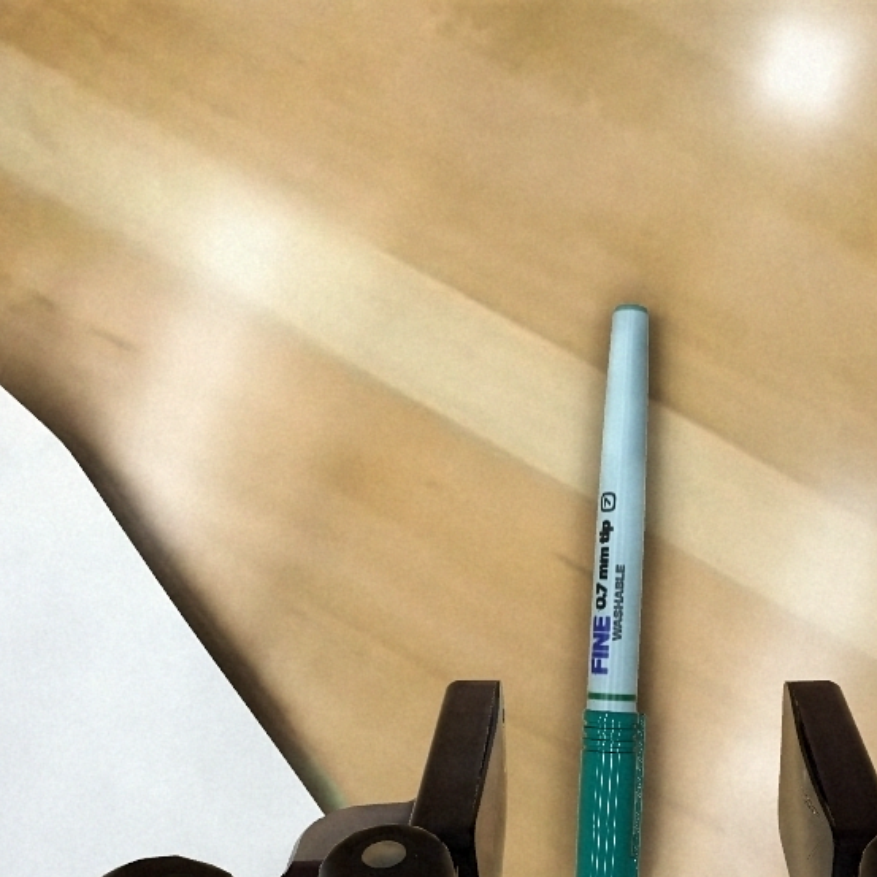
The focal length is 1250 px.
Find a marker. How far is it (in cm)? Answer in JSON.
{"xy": [622, 673], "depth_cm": 26.3}
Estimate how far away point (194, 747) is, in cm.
26.4
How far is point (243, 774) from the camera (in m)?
0.264
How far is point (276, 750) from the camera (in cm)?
26.4
